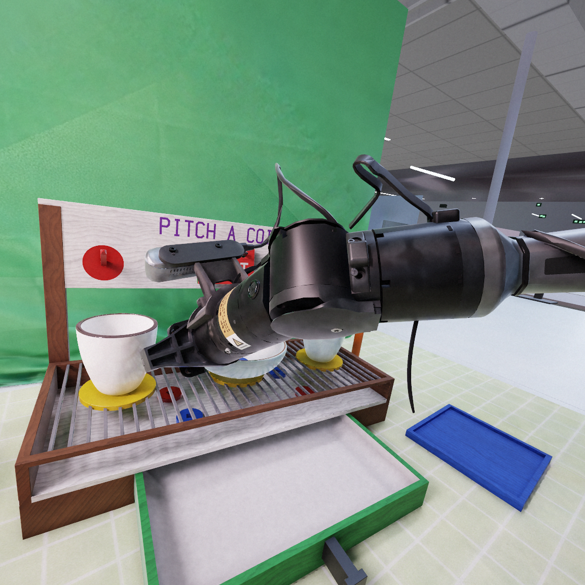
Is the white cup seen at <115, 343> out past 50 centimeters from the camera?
No.
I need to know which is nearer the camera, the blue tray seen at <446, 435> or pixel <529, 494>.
Pixel <529, 494>.
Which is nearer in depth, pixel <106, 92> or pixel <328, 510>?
Pixel <328, 510>.
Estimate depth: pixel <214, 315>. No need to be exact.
24 centimeters.
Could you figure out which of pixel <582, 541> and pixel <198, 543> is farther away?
Pixel <582, 541>.
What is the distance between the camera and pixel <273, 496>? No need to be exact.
30 centimeters.
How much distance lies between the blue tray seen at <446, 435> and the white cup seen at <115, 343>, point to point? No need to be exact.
46 centimeters.
